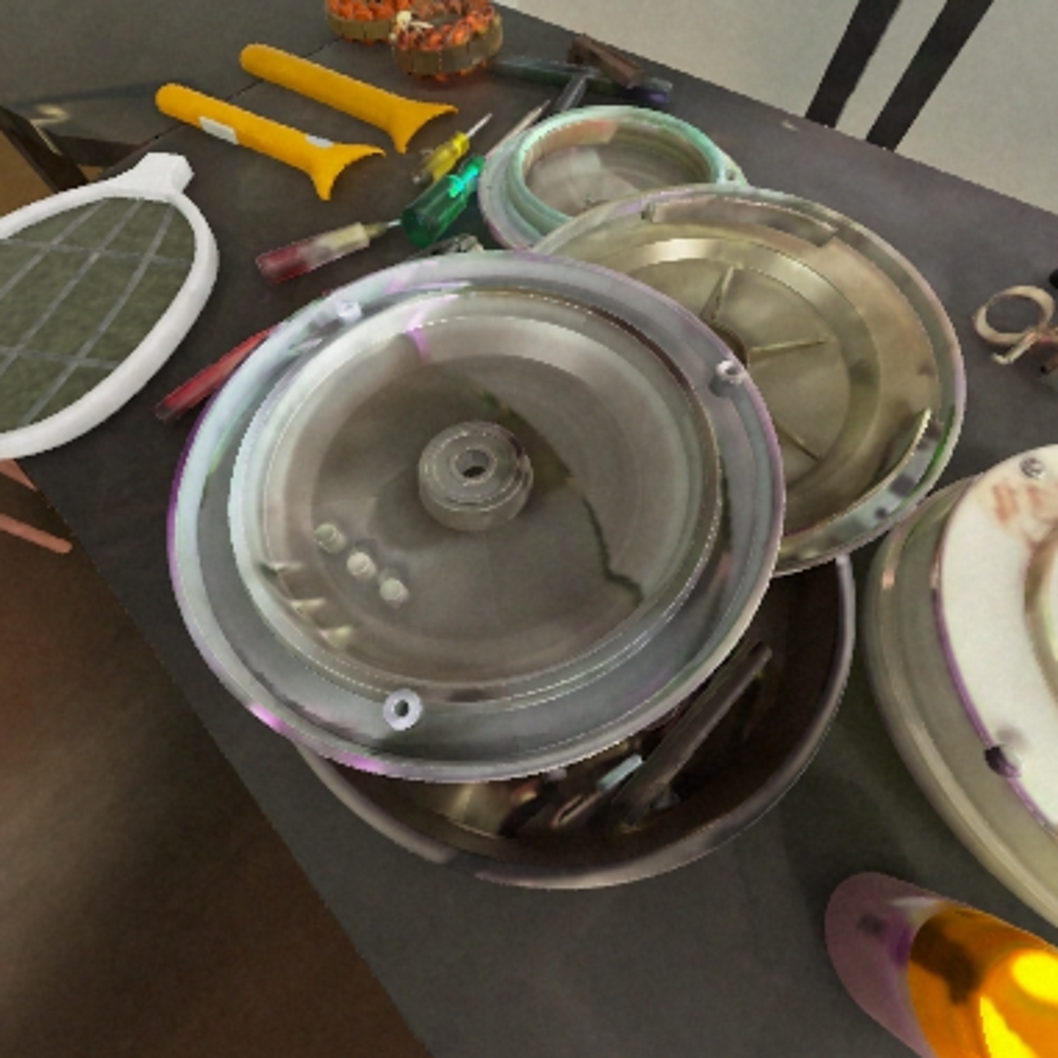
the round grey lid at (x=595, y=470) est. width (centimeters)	19.4
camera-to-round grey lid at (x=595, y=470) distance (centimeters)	16.6
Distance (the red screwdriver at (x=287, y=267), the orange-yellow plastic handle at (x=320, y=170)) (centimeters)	12.0
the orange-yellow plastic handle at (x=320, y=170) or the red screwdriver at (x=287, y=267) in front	red screwdriver
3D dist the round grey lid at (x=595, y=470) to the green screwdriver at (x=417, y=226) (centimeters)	28.0
